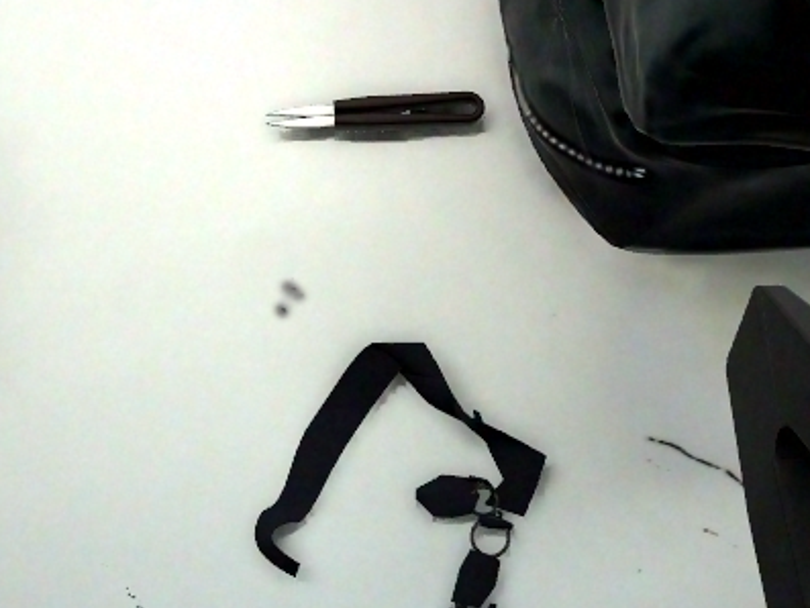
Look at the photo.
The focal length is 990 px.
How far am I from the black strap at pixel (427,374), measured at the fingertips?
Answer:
34 centimetres
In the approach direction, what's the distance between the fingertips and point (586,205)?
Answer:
28 centimetres
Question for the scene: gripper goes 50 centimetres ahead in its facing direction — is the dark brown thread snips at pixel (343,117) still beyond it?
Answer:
no
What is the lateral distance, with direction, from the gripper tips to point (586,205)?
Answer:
right 11 centimetres
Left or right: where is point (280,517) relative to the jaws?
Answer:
left
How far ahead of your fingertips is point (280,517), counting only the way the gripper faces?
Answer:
16 centimetres
